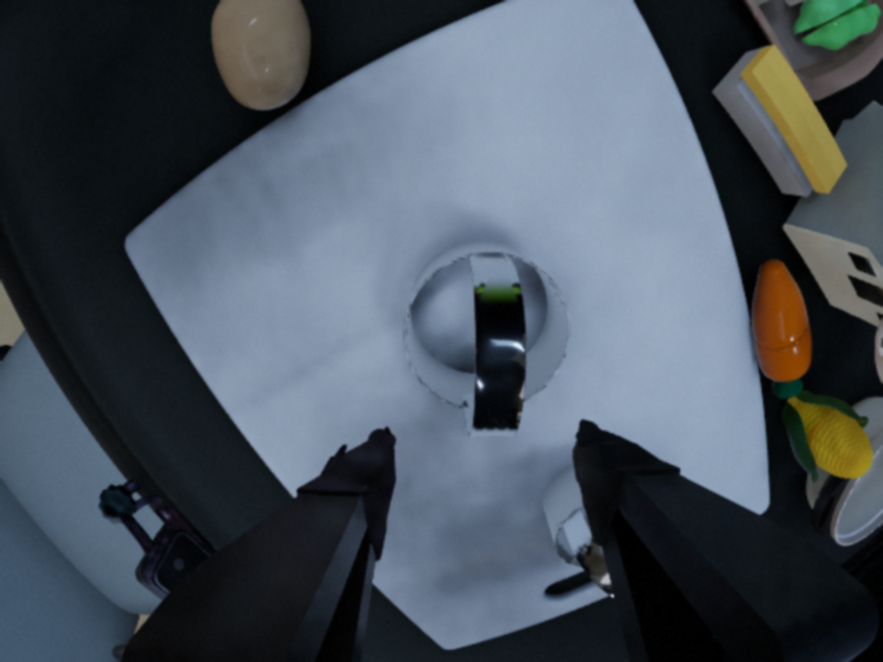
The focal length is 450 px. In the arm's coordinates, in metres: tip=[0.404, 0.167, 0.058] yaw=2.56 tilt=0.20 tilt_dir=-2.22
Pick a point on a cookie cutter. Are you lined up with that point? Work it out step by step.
Cookie cutter: at (497, 309)
Spot straight below the gripper: (477, 401)
Error right in the image ≈ 0.007 m
Error up in the image ≈ 0.025 m
Image right, in the arm's axes = (cos(yaw), sin(yaw)) = (cos(2.56), sin(2.56)) = (-0.836, 0.549)
Image up, in the arm's axes = (-sin(yaw), cos(yaw)) = (-0.549, -0.836)
Move = error right × image right + error up × image up = 0.007 × (-0.836, 0.549) + 0.025 × (-0.549, -0.836) = (-0.020, -0.017) m
Target = tip + move = (0.404, 0.167) + (-0.020, -0.017) = (0.384, 0.150) m
Length of the move = √((-0.020)² + (-0.017)²) = 0.026 m
Lined up (within 0.02 m)? 0.026 ≥ 0.02, so no
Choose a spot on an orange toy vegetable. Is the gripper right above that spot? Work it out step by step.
Orange toy vegetable: at (785, 337)
Spot straight below the gripper: (477, 401)
Error right in the image ≈ 0.166 m
Error up in the image ≈ -0.002 m
Image right, in the arm's axes = (cos(yaw), sin(yaw)) = (cos(2.56), sin(2.56)) = (-0.836, 0.549)
Image up, in the arm's axes = (-sin(yaw), cos(yaw)) = (-0.549, -0.836)
Move = error right × image right + error up × image up = 0.166 × (-0.836, 0.549) + (-0.002) × (-0.549, -0.836) = (-0.138, 0.093) m
Target = tip + move = (0.404, 0.167) + (-0.138, 0.093) = (0.266, 0.260) m
Length of the move = √((-0.138)² + 0.093²) = 0.166 m
Lined up (within 0.02 m)? 0.166 ≥ 0.02, so no
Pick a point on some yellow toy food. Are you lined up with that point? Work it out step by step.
Yellow toy food: at (842, 451)
Spot straight below the gripper: (477, 401)
Error right in the image ≈ 0.214 m
Error up in the image ≈ -0.059 m
Image right, in the arm's axes = (cos(yaw), sin(yaw)) = (cos(2.56), sin(2.56)) = (-0.836, 0.549)
Image up, in the arm's axes = (-sin(yaw), cos(yaw)) = (-0.549, -0.836)
Move = error right × image right + error up × image up = 0.214 × (-0.836, 0.549) + (-0.059) × (-0.549, -0.836) = (-0.147, 0.167) m
Target = tip + move = (0.404, 0.167) + (-0.147, 0.167) = (0.257, 0.334) m
Length of the move = √((-0.147)² + 0.167²) = 0.222 m
Lined up (within 0.02 m)? 0.222 ≥ 0.02, so no
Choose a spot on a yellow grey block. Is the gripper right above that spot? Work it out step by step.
Yellow grey block: at (781, 159)
Spot straight below the gripper: (477, 401)
Error right in the image ≈ 0.159 m
Error up in the image ≈ 0.087 m
Image right, in the arm's axes = (cos(yaw), sin(yaw)) = (cos(2.56), sin(2.56)) = (-0.836, 0.549)
Image up, in the arm's axes = (-sin(yaw), cos(yaw)) = (-0.549, -0.836)
Move = error right × image right + error up × image up = 0.159 × (-0.836, 0.549) + 0.087 × (-0.549, -0.836) = (-0.181, 0.015) m
Target = tip + move = (0.404, 0.167) + (-0.181, 0.015) = (0.223, 0.182) m
Length of the move = √((-0.181)² + 0.015²) = 0.182 m
Lined up (within 0.02 m)? 0.182 ≥ 0.02, so no
